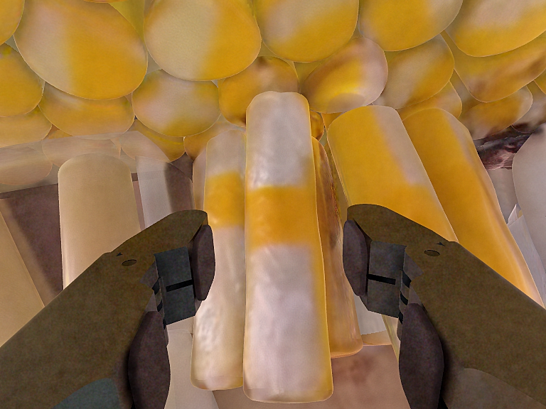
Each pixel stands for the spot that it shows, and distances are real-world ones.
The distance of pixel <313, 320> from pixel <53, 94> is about 303 millimetres.
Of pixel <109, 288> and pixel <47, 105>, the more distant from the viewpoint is pixel <47, 105>.
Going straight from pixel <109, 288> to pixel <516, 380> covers 103 millimetres.
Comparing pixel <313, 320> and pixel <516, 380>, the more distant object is pixel <313, 320>.
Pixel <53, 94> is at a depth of 298 millimetres.
